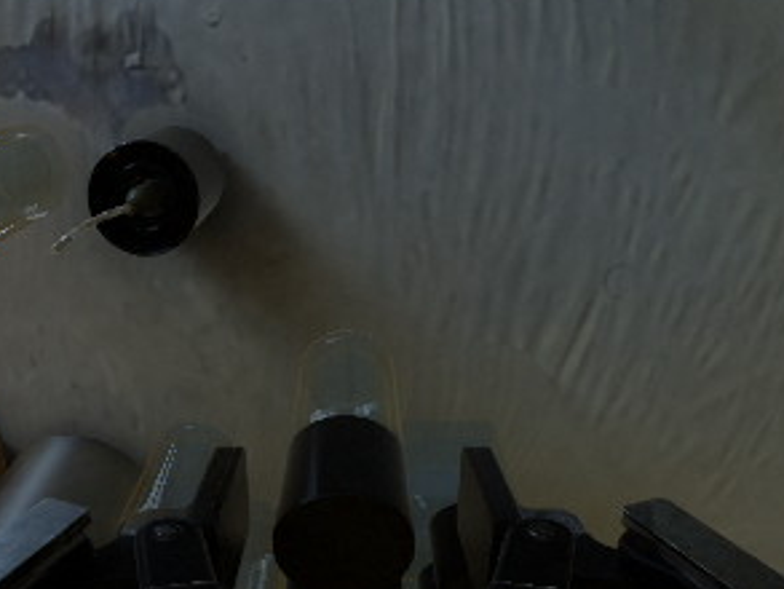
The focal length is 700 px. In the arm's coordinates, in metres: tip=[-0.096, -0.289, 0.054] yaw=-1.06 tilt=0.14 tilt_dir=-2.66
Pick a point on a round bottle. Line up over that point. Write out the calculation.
Round bottle: pixel (365, 386)
Going straight down, the gripper lands at: (353, 439)
Error right in the picture ~ 0.003 m
Error up in the picture ~ 0.006 m
Picture right, in the arm's axes = (cos(yaw), sin(yaw)) = (cos(-1.06), sin(-1.06)) = (0.489, -0.872)
Picture up, in the arm's axes = (-sin(yaw), cos(yaw)) = (0.872, 0.489)
Move = error right * picture right + error up * picture up = 0.003 * (0.489, -0.872) + 0.006 * (0.872, 0.489) = (0.007, 0.000) m
Target = tip + move = (-0.096, -0.289) + (0.007, 0.000) = (-0.089, -0.289) m
Distance to move = sqrt(0.007**2 + 0.000**2) = 0.007 m
Lined up to begin with (within 0.02 m)? 0.007 < 0.02, so yes
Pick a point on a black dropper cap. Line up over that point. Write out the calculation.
Black dropper cap: pixel (153, 199)
Going straight down, the gripper lands at: (353, 439)
Error right in the picture ~ -0.053 m
Error up in the picture ~ 0.058 m
Picture right, in the arm's axes = (cos(yaw), sin(yaw)) = (cos(-1.06), sin(-1.06)) = (0.489, -0.872)
Picture up, in the arm's axes = (-sin(yaw), cos(yaw)) = (0.872, 0.489)
Move = error right * picture right + error up * picture up = -0.053 * (0.489, -0.872) + 0.058 * (0.872, 0.489) = (0.025, 0.075) m
Target = tip + move = (-0.096, -0.289) + (0.025, 0.075) = (-0.071, -0.214) m
Distance to move = sqrt(0.025**2 + 0.075**2) = 0.079 m
Lined up to begin with (within 0.02 m)? 0.079 >= 0.02, so no
